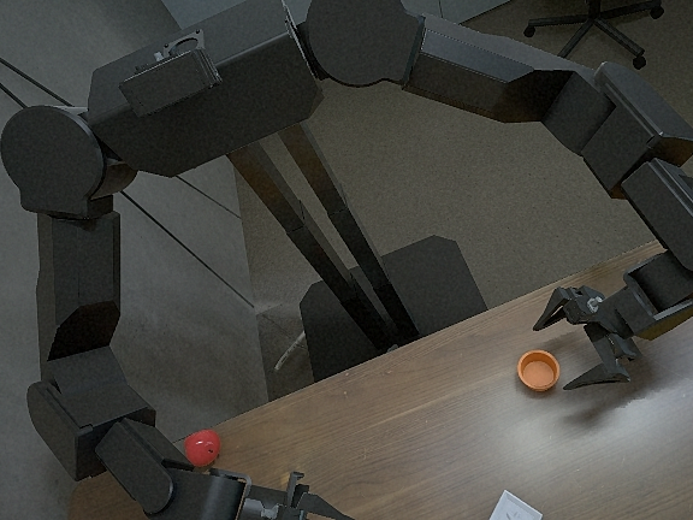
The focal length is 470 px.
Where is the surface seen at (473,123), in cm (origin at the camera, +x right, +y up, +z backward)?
(61.4, 65.8, -222.1)

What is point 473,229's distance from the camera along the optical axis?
191.7 centimetres

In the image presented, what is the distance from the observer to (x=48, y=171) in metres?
0.604

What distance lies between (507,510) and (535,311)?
0.316 meters

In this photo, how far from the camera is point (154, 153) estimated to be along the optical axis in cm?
61.6

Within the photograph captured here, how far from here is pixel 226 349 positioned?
1695mm

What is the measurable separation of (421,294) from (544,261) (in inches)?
21.27

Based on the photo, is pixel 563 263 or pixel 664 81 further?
pixel 664 81

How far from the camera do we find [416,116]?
2.376 meters

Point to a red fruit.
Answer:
(201, 443)

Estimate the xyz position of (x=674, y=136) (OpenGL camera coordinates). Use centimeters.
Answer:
(38.8, 14.6, -52.6)

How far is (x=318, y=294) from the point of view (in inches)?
67.27

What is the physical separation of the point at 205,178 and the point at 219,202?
12.3 cm

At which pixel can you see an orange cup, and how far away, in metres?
(546,372), 0.712 metres

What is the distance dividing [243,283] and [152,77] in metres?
1.656

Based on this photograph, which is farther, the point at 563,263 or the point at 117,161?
the point at 563,263

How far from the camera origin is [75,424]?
641 millimetres

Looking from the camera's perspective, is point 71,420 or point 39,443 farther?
point 39,443

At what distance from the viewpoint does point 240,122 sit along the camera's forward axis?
605mm
